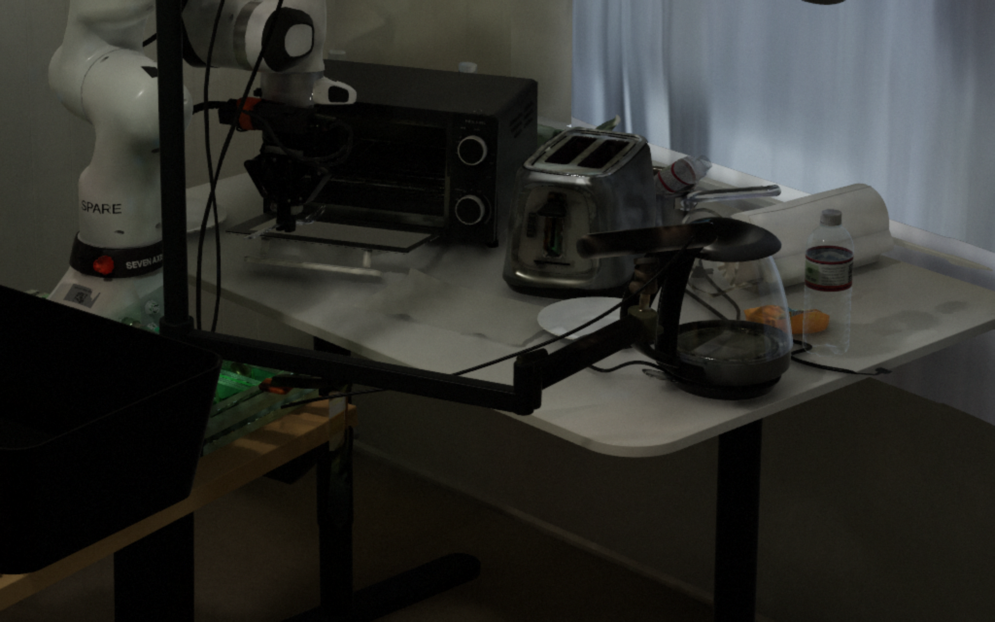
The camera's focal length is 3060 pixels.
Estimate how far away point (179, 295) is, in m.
3.69
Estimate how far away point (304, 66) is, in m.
4.19
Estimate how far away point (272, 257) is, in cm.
444.4
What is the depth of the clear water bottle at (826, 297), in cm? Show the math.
Physical size ≈ 17.7 cm
Endpoints: (824, 356), (830, 226)
Size in pixels = √((830 - 824)² + (356 - 226)²) = 130 px
Depth = focal length · physical size / size in pixels = 3060 · 17.7 / 130 = 416.6 cm
